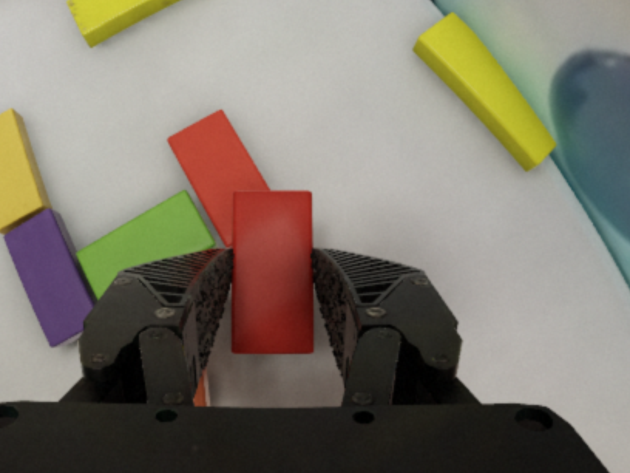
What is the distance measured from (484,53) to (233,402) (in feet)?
0.71

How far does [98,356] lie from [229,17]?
8.62 inches

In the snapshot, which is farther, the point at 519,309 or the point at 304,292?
the point at 519,309

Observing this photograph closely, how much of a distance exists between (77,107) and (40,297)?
0.10 m

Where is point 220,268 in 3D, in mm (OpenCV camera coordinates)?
(-31, 11, 167)

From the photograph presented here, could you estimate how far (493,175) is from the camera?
0.26 meters

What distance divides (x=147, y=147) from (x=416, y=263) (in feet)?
0.47

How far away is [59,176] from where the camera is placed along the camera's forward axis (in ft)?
0.78

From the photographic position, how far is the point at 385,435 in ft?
0.19

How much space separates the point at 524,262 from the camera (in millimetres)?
249

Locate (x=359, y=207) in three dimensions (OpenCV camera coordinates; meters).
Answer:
(0.021, -0.014, 0.247)

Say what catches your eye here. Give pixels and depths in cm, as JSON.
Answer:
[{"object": "pale yellow short block", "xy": [2, 150], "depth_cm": 22.3}, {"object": "light red block", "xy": [209, 166], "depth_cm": 22.9}]

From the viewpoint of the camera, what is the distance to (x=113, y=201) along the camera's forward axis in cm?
23.8

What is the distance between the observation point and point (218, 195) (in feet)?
0.74

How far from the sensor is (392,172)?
0.824 ft

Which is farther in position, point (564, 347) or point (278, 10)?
point (278, 10)

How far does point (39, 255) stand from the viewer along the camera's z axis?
0.707ft

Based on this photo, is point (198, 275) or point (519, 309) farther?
point (519, 309)
